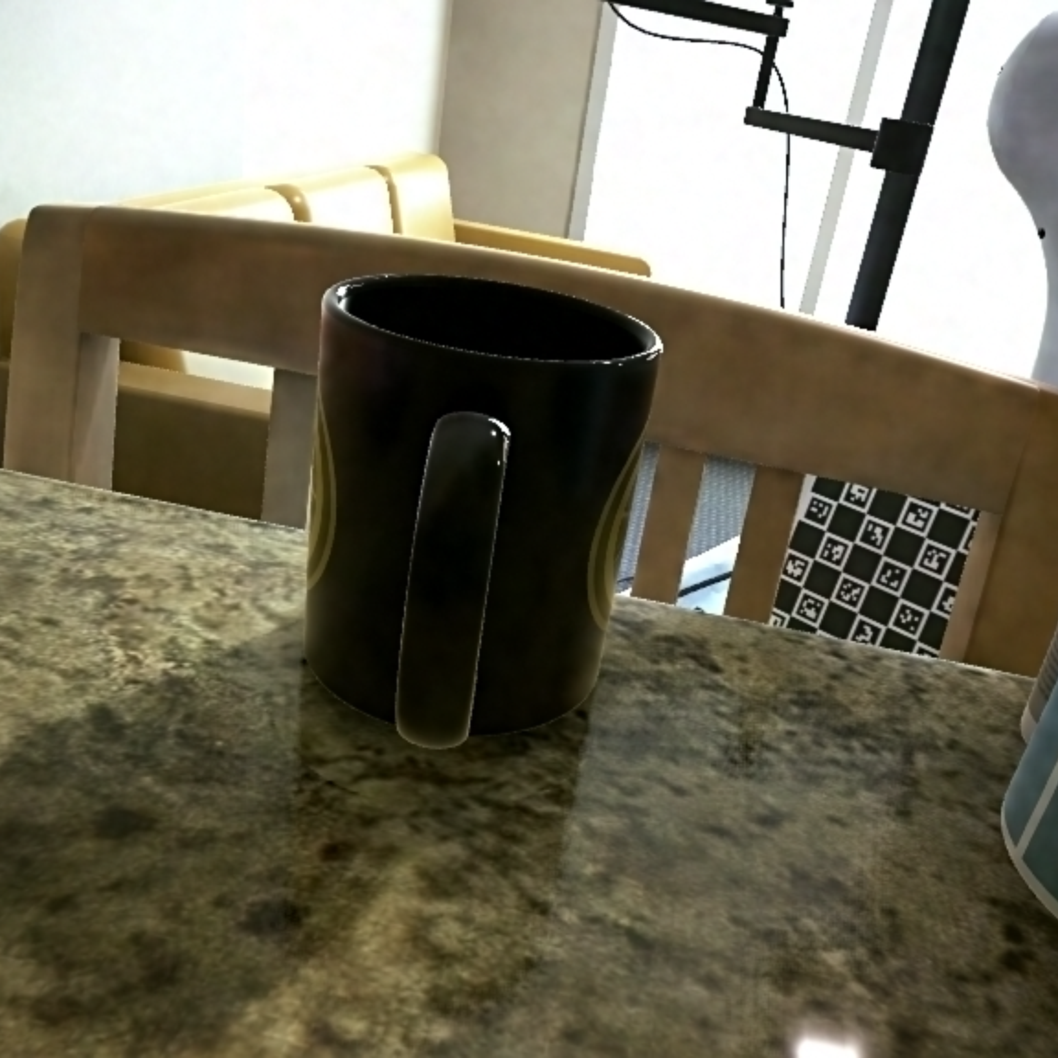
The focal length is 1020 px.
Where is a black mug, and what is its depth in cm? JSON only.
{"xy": [450, 544], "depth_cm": 19.5}
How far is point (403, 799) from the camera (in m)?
0.232
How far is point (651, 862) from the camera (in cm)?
22.6
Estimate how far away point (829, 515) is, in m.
0.661
